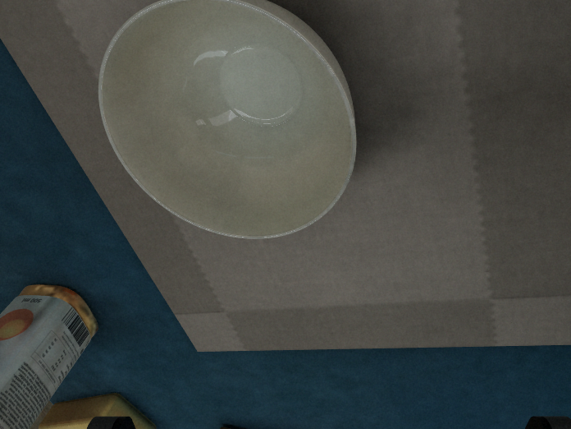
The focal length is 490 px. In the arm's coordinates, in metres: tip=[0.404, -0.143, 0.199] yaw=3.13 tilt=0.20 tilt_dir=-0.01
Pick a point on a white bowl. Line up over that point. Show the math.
White bowl: pixel (237, 137)
Spot straight below the gripper: (392, 92)
Offset right in the image ≈ -0.084 m
Offset up in the image ≈ -0.030 m
Image right, in the arm's axes = (cos(yaw), sin(yaw)) = (cos(3.13), sin(3.13)) = (-1.000, 0.012)
Image up, in the arm's axes = (-sin(yaw), cos(yaw)) = (-0.012, -1.000)
Move = offset right × image right + offset up × image up = -0.084 × (-1.000, 0.012) + (-0.030) × (-0.012, -1.000) = (0.084, 0.029) m
Target = tip + move = (0.404, -0.143) + (0.084, 0.029) = (0.488, -0.114) m
Distance to move = √(0.084² + 0.029²) = 0.089 m
Lined up already (within 0.02 m)? 0.089 ≥ 0.02, so no
